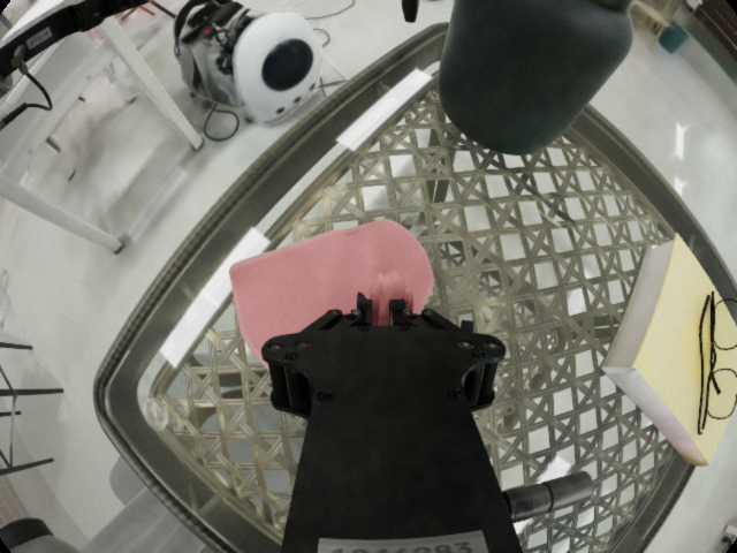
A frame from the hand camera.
How far back from the lens is the surface at <676, 380>?
=> 172 mm
Which of the pale yellow book @ <660, 364> and the surface at <203, 89> is at the greater distance from the camera?
=> the surface at <203, 89>
how far away is the surface at <676, 380> from the surface at <704, 288>
=> 108 mm
Range to the black framed eyeglasses @ <717, 316>?
=> 170 mm
Estimate the camera's range to the surface at <647, 277>.
=> 225 mm
Report the depth value at the surface at <704, 288>.
=> 187 mm
How far does the pale yellow book @ <660, 364> sit from the black framed eyeglasses @ <717, 316>?
=> 113 mm
Find the distance between the surface at <319, 434> and the camera.
=> 68 mm
